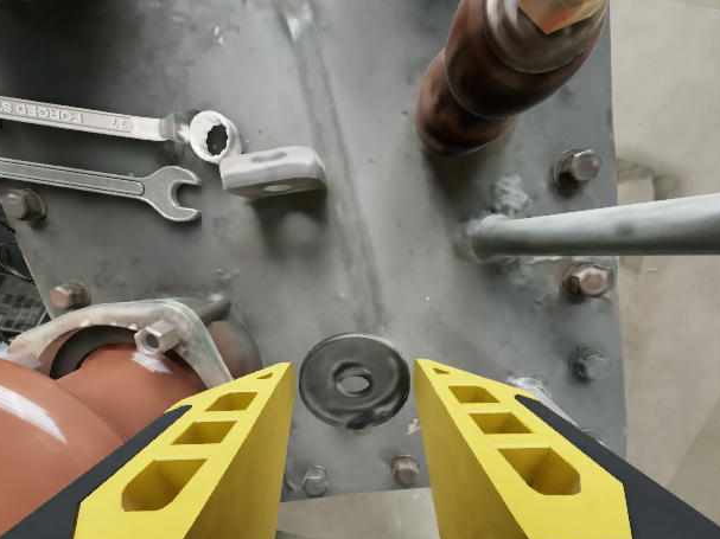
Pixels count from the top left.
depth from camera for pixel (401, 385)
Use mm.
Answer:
89
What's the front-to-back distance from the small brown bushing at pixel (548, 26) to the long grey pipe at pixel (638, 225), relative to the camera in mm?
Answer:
29
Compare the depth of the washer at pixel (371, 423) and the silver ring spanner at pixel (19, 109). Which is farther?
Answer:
silver ring spanner
